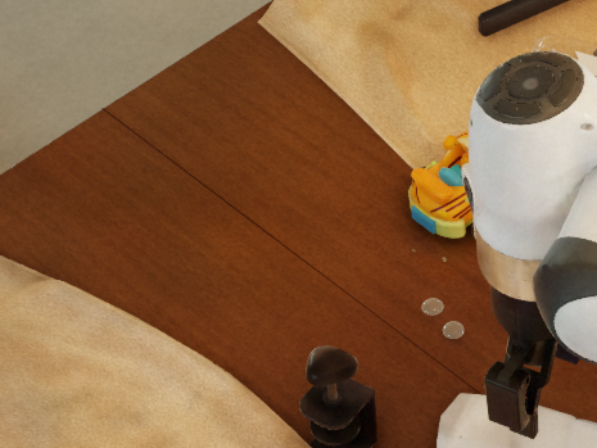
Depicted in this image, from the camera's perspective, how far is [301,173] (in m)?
1.960

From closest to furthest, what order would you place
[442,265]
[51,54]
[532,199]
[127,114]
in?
[532,199]
[442,265]
[127,114]
[51,54]

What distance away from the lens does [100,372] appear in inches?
69.96

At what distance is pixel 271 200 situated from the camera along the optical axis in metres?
1.937

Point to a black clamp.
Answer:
(335, 419)

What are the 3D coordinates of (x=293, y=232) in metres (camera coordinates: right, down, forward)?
(-0.005, 0.009, 1.904)

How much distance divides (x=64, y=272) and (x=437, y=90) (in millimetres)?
434

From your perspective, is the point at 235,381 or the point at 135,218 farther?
the point at 135,218

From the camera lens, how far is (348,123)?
2.007 meters

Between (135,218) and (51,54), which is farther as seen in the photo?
(51,54)

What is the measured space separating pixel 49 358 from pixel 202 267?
0.590 feet

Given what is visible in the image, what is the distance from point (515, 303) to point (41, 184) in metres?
0.722

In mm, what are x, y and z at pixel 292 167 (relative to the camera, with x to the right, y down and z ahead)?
(-6, -57, 1968)

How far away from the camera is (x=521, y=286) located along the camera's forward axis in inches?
53.61

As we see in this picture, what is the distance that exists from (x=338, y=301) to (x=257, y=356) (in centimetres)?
9.9

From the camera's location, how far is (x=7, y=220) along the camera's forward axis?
194.3 cm

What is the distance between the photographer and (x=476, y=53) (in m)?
2.056

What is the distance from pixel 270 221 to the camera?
191.7cm
